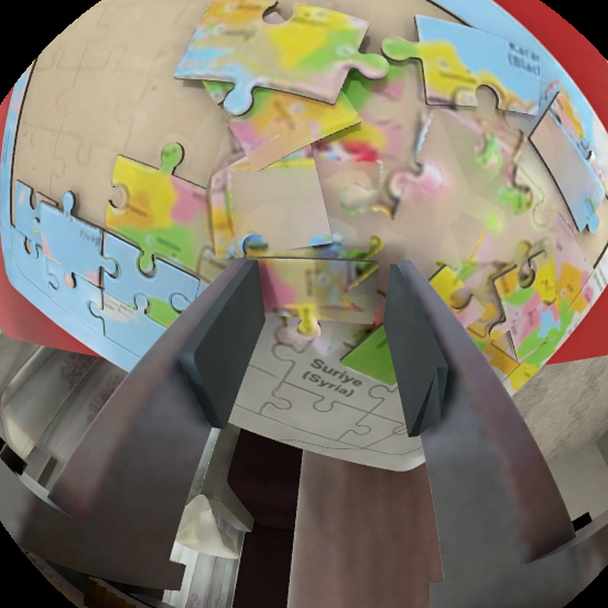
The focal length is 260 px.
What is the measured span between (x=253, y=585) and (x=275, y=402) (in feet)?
3.814

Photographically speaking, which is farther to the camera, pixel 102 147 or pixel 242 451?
pixel 242 451

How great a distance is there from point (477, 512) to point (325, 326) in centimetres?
7.7

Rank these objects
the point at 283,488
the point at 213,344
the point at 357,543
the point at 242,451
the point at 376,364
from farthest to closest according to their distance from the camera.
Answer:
1. the point at 242,451
2. the point at 283,488
3. the point at 357,543
4. the point at 376,364
5. the point at 213,344

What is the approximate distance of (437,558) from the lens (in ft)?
0.403

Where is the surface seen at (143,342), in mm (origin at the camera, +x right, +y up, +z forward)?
(-77, -17, 109)

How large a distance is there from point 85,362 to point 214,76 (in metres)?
0.499

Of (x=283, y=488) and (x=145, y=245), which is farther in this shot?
(x=283, y=488)

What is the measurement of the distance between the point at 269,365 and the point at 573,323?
148mm

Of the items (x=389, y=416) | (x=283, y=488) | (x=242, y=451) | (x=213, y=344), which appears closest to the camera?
(x=213, y=344)

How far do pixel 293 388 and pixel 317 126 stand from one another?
0.328 ft

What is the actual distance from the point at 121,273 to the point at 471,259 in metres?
0.132

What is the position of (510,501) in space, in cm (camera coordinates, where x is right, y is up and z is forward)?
(2.1, -2.0, 1.5)

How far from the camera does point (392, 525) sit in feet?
0.504

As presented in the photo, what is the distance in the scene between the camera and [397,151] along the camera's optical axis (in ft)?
0.204

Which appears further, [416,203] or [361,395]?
[361,395]

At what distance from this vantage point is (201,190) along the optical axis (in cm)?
7.3

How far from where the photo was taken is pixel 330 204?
0.238 feet

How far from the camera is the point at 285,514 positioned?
685 millimetres

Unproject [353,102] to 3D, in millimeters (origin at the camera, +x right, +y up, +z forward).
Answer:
(12, 55, 57)

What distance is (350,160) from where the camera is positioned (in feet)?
0.214

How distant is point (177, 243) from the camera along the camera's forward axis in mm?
83

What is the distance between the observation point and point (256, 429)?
133 millimetres
